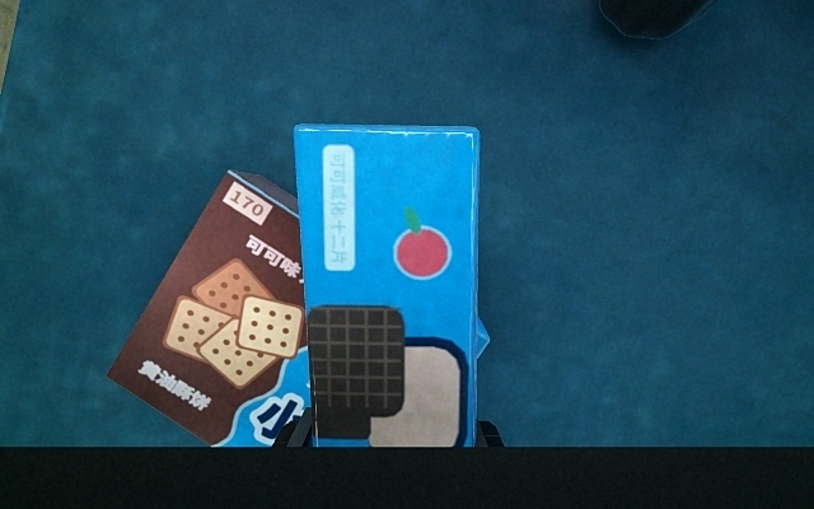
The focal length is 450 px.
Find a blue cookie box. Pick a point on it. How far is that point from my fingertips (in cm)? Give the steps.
Where the fingertips would meet: pixel (390, 435), depth ≈ 17.3 cm
Blue cookie box: pixel (392, 300), depth ≈ 13.0 cm
Ahead = object depth - fingertip depth = 13.0 - 17.3 = -4.3 cm
Right of the fingertips ≈ 0.2 cm
Down from the fingertips ≈ -5.6 cm
Straight-line distance = √(ahead² + right² + down²) = √((-4.3)² + 0.2² + (-5.6)²) = 7.1 cm
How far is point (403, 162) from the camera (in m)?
0.126
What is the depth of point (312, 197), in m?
0.127
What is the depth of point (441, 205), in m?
0.127
